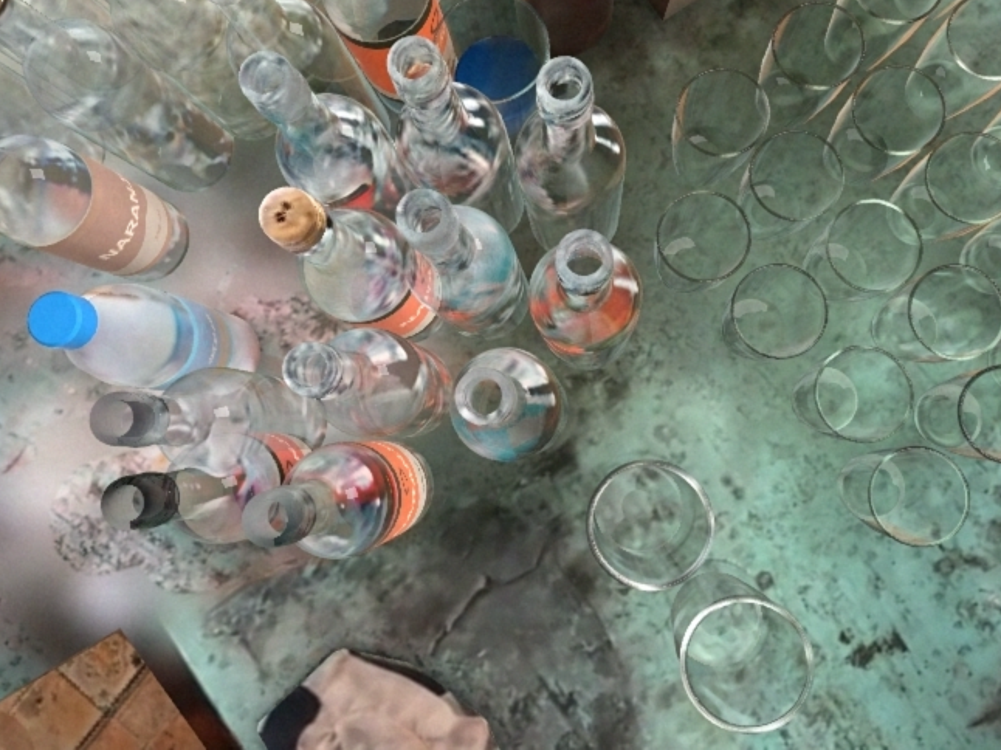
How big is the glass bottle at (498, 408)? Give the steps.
True size: about 6.5 cm
Endpoints: (455, 430), (557, 379)
Size in pixels = sqrt((557 - 455)^2 + (430 - 379)^2) = 114 px
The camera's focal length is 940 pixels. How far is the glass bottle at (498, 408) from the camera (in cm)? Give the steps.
Depth = focal length * true size / size in pixels = 940 * 6.5 / 114 = 53.6 cm
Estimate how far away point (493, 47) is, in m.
0.651
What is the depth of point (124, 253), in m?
0.644
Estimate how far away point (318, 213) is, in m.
0.435
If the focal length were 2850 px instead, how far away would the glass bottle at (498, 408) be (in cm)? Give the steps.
Depth = focal length * true size / size in pixels = 2850 * 6.5 / 114 = 162.5 cm
